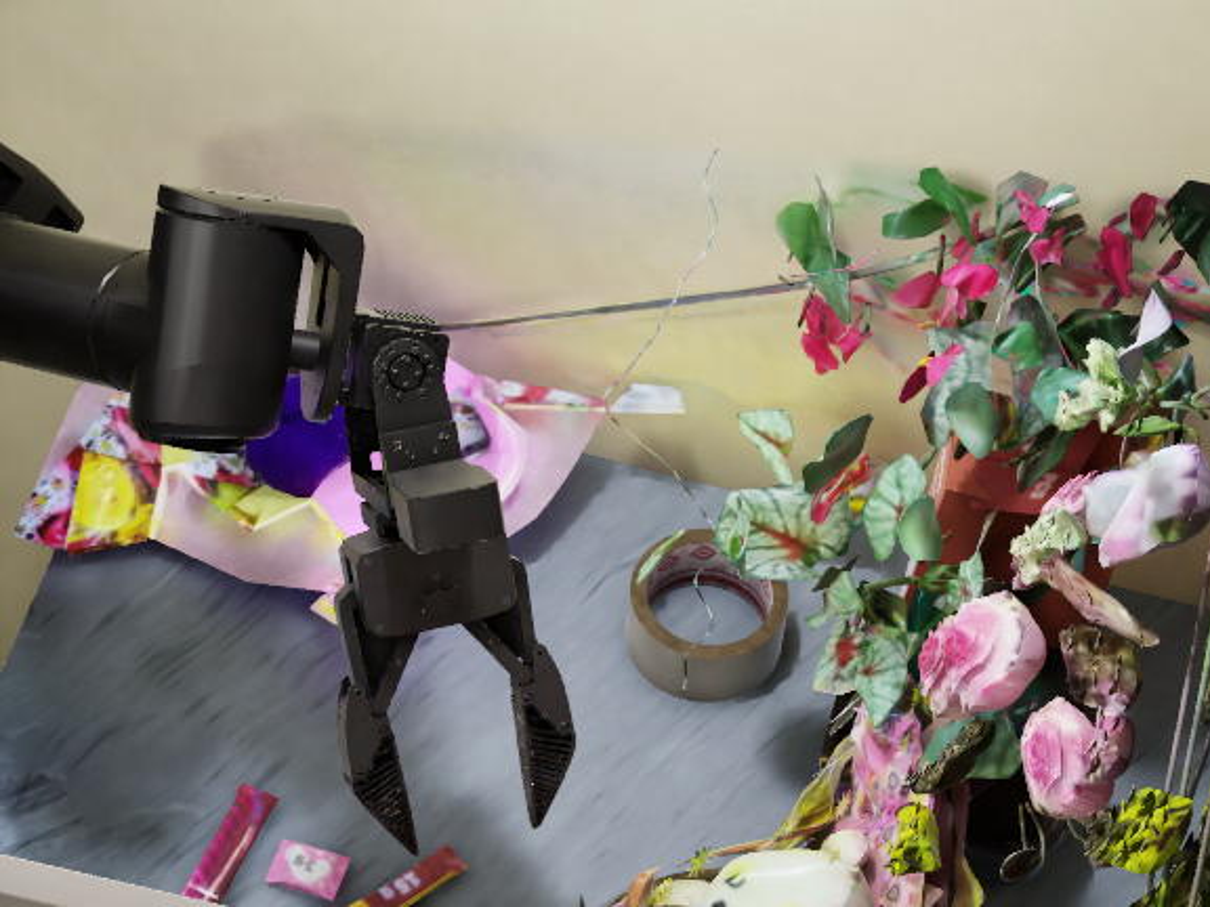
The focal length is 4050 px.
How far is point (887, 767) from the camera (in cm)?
205.6
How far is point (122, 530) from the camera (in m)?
2.363
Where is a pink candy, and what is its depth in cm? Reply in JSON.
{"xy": [320, 880], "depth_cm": 224.5}
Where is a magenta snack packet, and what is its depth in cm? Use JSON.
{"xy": [242, 828], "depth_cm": 226.0}
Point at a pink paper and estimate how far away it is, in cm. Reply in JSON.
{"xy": [517, 446], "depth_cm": 238.0}
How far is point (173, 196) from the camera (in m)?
2.007
